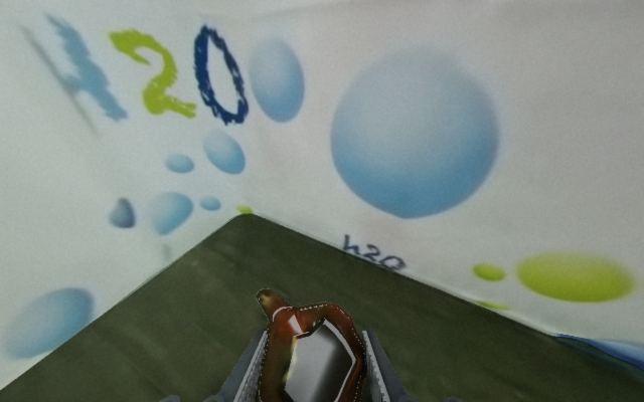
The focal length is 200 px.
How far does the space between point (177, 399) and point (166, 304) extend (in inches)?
6.44

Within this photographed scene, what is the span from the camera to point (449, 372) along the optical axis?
173mm

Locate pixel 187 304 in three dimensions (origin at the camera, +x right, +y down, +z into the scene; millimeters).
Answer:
(-147, 113, 217)

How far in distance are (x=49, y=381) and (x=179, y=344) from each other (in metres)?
0.096

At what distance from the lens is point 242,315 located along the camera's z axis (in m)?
0.208

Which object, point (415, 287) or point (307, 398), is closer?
point (307, 398)

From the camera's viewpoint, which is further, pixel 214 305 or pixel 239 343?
pixel 214 305

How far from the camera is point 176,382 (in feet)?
0.542

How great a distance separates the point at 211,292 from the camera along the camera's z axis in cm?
22.7

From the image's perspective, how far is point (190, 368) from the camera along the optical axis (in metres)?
0.173

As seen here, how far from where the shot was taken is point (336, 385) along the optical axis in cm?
13.0

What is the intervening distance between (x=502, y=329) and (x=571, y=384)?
0.050m

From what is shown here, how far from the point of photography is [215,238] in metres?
0.294

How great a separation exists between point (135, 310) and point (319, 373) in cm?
21.1

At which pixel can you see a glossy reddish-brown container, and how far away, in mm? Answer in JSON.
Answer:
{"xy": [306, 352], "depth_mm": 145}

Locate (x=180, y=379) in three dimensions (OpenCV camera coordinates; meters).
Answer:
(-0.119, 0.150, 0.167)

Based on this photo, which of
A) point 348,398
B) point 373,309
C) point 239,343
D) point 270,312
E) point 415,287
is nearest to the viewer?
point 348,398

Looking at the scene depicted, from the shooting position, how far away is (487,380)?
0.169 meters
